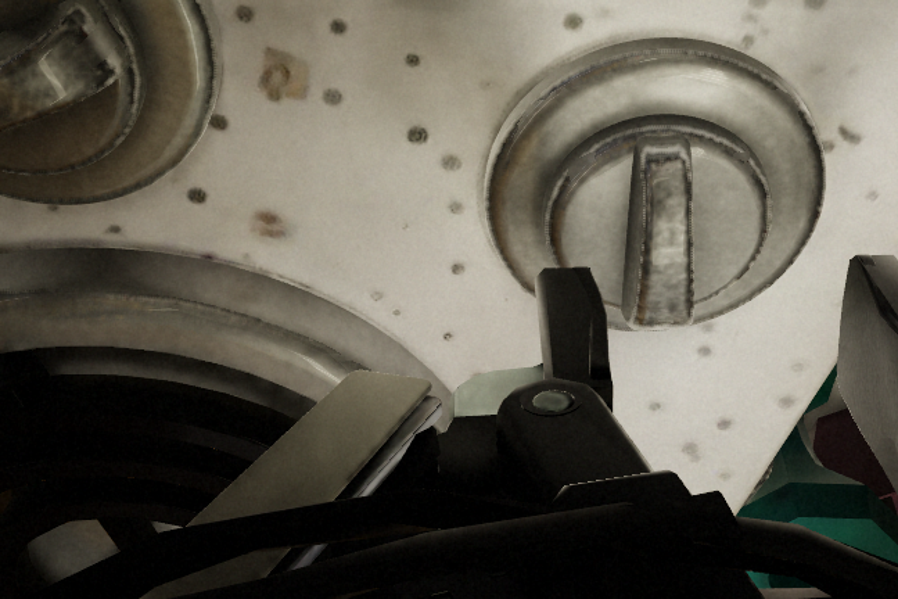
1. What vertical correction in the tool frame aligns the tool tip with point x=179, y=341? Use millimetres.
Down 11 mm.
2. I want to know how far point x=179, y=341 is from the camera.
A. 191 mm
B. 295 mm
A. 191 mm
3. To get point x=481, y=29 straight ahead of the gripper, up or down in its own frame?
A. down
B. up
B. up
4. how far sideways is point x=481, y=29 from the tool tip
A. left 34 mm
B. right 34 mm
A. left 34 mm
